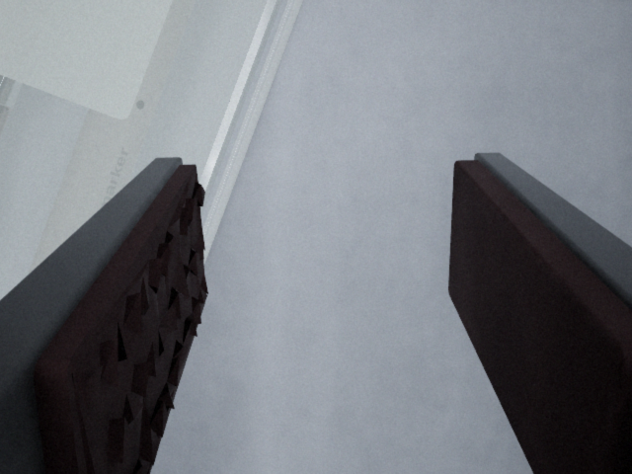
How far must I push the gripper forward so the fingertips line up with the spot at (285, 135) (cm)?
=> 6.4 cm
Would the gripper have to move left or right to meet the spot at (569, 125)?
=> right
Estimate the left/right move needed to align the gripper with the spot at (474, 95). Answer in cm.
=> right by 3.4 cm
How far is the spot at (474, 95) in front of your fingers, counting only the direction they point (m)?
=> 0.068 m
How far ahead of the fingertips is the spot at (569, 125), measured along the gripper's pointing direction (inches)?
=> 2.6 in
